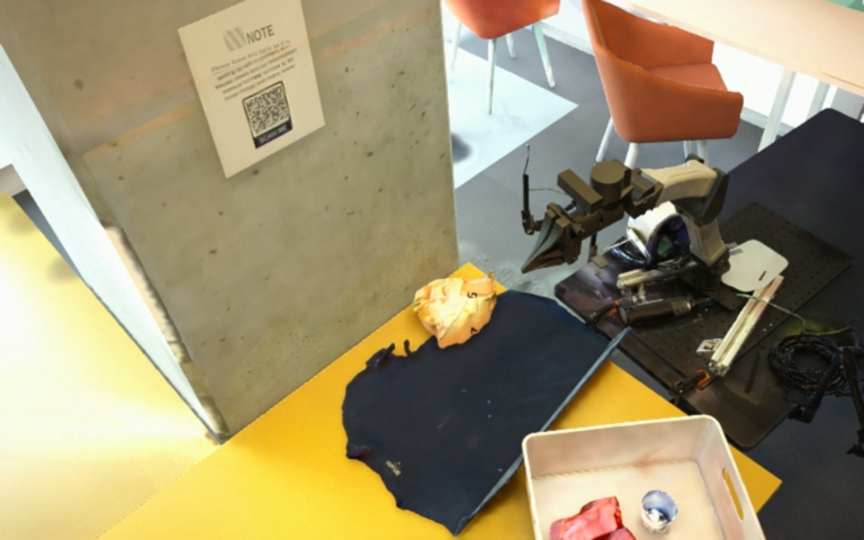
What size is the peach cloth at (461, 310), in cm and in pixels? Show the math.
True size ≈ 18.8 cm
Opposite edges: (419, 317), (494, 305)
Size in the image = √((494 - 419)² + (317 - 305)²) = 76 px
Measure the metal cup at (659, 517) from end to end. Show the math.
True size ≈ 8.0 cm
Opposite edges: (659, 490), (659, 532)
Size in the image = 532 - 490 = 42 px
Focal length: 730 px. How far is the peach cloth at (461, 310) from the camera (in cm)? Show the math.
Depth = focal length × true size / size in the image = 730 × 18.8 / 76 = 180.6 cm
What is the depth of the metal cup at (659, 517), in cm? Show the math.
Depth = focal length × true size / size in the image = 730 × 8.0 / 42 = 139.0 cm
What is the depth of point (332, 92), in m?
1.349
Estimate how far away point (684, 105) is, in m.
2.648
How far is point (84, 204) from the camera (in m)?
1.192
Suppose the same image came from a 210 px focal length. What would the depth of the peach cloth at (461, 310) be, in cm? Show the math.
Depth = focal length × true size / size in the image = 210 × 18.8 / 76 = 51.9 cm
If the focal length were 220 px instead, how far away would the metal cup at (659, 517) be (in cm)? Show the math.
Depth = focal length × true size / size in the image = 220 × 8.0 / 42 = 41.9 cm
